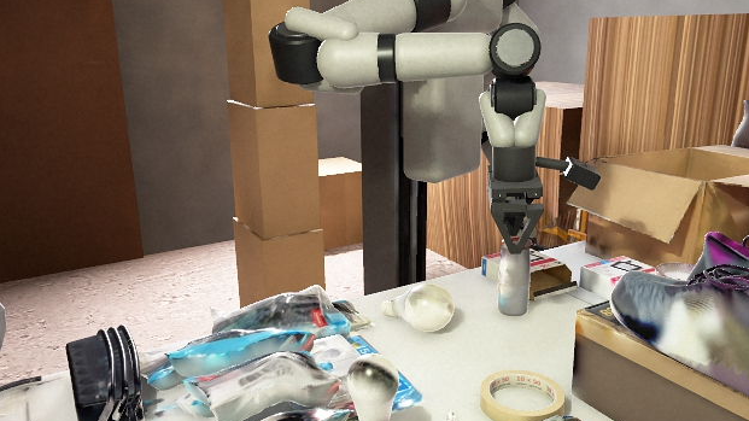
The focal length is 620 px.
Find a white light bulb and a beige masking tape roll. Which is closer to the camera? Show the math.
White light bulb: pixel (370, 402), depth ≈ 61.5 cm
Beige masking tape roll: pixel (557, 398), depth ≈ 72.1 cm
Comparison: 61.5 < 72.1
Answer: white light bulb
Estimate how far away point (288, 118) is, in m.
2.084
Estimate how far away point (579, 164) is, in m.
0.806
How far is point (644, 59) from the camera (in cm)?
203.3
